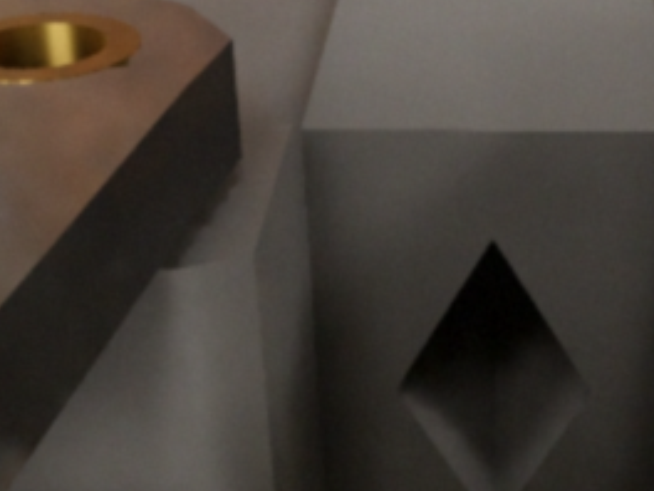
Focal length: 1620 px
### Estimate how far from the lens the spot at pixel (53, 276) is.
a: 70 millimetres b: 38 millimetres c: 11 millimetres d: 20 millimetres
b

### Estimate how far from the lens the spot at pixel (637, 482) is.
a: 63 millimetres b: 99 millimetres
a

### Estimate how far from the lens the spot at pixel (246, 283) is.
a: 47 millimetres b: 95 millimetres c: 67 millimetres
a

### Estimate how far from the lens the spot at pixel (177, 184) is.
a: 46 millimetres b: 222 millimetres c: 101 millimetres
a

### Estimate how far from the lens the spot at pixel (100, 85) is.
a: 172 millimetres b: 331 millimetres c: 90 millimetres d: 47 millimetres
d

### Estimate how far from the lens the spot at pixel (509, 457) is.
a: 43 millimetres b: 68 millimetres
b

